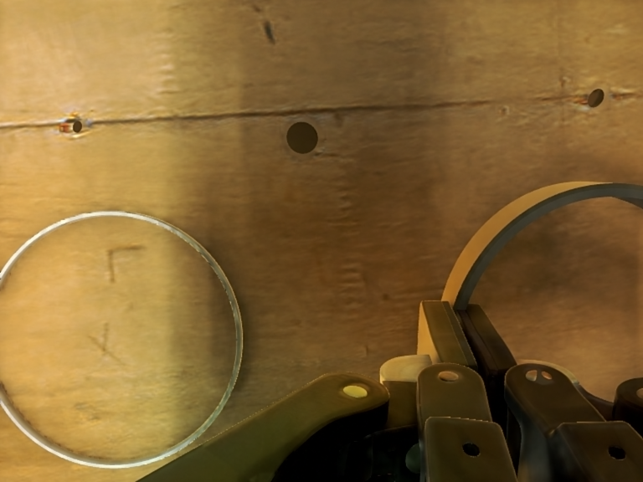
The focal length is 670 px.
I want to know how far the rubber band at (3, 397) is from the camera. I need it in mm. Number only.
207

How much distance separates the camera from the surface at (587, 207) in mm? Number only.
206

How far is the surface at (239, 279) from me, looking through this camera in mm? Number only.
208

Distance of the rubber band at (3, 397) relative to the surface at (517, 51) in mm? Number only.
190

